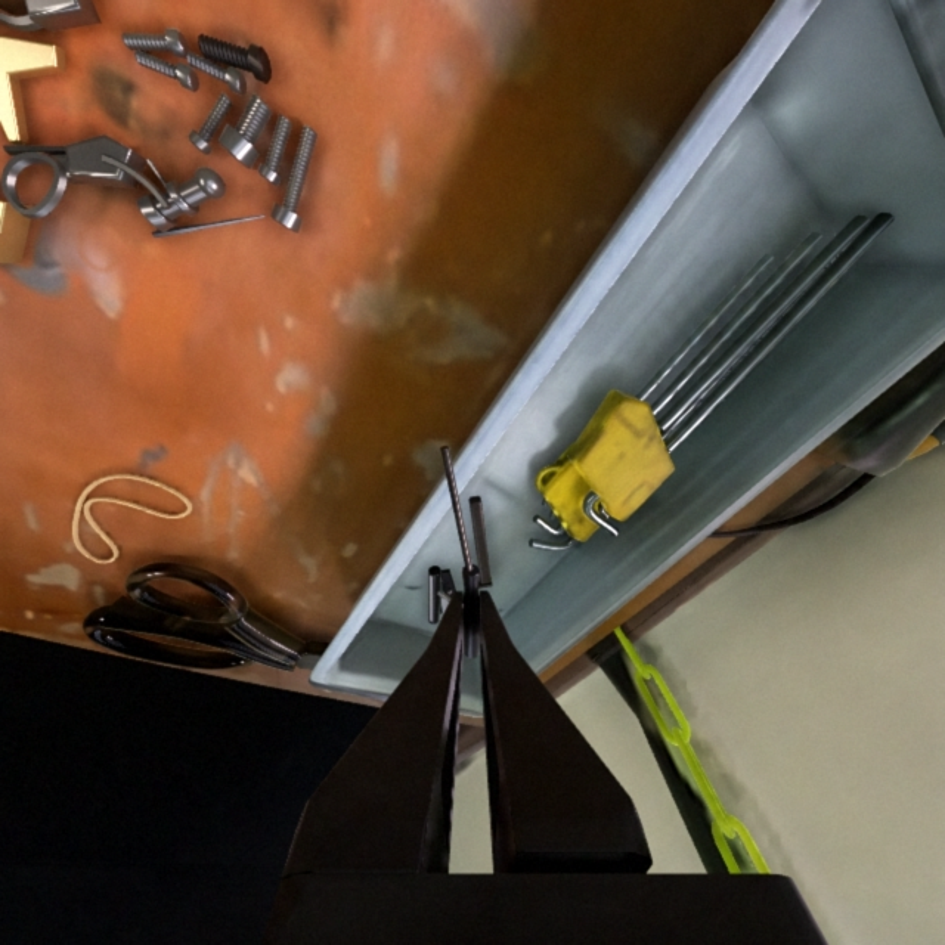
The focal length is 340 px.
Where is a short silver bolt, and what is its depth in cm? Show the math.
Location: (247, 157)
Endpoints: (231, 154), (271, 110)
Apparent span = √((271 − 231)² + (154 − 110)²) = 59 px
Real span ≈ 1.8 cm
Depth = focal length × real span ÷ apparent span = 340 × 1.8 ÷ 59 = 10.4 cm
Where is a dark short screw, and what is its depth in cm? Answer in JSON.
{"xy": [211, 47], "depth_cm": 9.2}
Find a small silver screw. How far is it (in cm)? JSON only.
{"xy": [148, 40], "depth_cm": 9.2}
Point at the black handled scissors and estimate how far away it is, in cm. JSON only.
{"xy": [114, 622], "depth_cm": 18.8}
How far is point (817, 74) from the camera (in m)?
0.095
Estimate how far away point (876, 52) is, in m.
0.084
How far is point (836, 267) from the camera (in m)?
0.122
